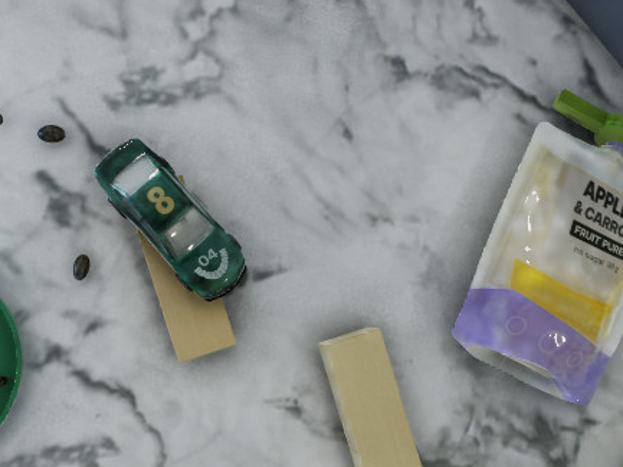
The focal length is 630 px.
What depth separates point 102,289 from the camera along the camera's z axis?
10.33 inches

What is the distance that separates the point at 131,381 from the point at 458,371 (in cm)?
14.8

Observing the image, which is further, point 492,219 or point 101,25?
point 492,219

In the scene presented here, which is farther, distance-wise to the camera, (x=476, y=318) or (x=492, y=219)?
(x=492, y=219)

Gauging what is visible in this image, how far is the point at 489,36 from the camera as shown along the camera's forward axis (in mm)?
316

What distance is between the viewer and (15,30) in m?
0.266

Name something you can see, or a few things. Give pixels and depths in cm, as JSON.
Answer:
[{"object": "dark green toy car", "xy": [193, 239], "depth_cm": 24.5}, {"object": "fruit puree pouch", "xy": [574, 201], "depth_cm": 29.0}, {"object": "wooden block", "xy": [360, 352], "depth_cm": 26.9}]

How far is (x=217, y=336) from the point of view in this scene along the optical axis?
0.256m

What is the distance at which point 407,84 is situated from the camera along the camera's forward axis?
30.4 cm

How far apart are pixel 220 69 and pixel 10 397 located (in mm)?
167

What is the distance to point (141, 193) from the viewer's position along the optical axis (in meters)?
0.237

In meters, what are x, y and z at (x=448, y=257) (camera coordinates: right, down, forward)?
(0.062, 0.012, 0.300)

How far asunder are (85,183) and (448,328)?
0.575 ft

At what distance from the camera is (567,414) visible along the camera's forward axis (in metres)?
0.305

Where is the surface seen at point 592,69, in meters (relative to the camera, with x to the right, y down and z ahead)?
(0.134, -0.079, 0.327)

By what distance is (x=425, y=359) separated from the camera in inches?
11.50

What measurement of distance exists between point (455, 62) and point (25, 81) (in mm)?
196
